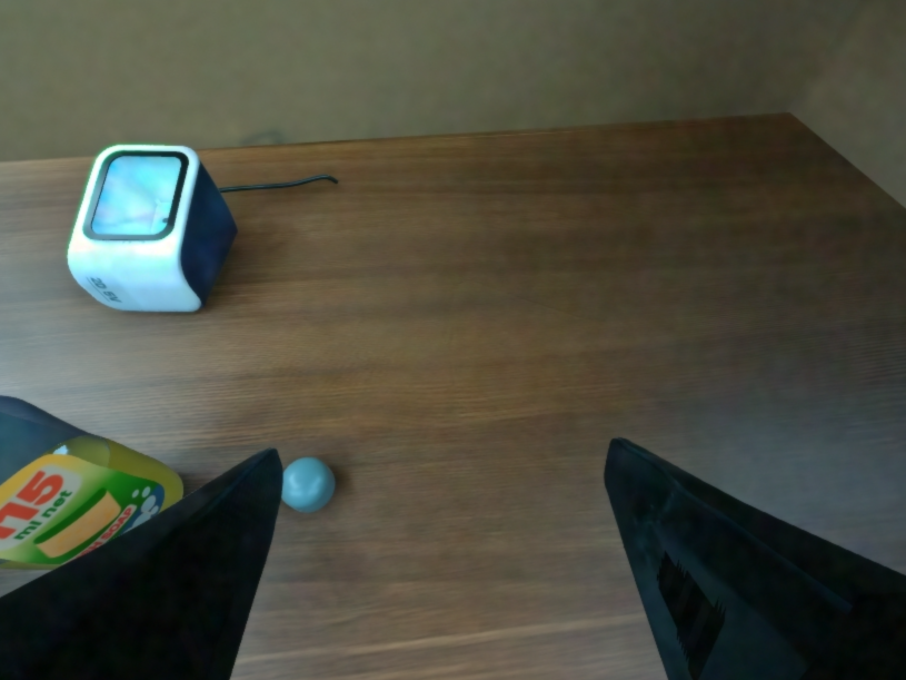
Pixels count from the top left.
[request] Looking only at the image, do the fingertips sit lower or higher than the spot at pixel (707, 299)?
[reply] Lower
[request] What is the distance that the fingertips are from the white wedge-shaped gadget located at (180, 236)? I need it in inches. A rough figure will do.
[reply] Roughly 12 in
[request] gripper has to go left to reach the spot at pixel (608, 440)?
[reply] Nope
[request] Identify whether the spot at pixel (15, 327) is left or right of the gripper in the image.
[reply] Left
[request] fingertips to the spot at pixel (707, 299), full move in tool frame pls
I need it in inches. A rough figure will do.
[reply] Right: 9 in, down: 2 in, forward: 10 in
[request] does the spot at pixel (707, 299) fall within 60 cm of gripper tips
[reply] Yep
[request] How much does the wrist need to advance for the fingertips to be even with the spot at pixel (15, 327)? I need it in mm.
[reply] Roughly 236 mm
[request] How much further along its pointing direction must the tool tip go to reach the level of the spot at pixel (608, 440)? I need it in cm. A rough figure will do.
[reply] Roughly 14 cm
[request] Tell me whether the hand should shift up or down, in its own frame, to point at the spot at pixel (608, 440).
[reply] Down
